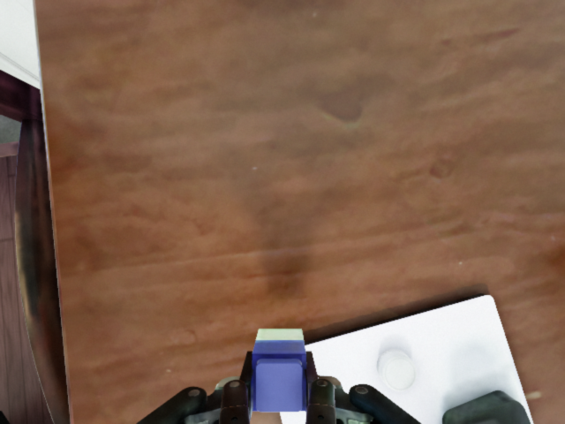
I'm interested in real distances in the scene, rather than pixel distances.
How far would I have to move to get from pixel <520, 372> to pixel <552, 102> in a straight line? Answer: 250 mm
Measure how far pixel <186, 33> and pixel <159, 324> are from each other. Answer: 269 mm
Let me know the depth of pixel <552, 102>. Answer: 245 mm
Pixel <186, 33> — depth? Answer: 246 mm
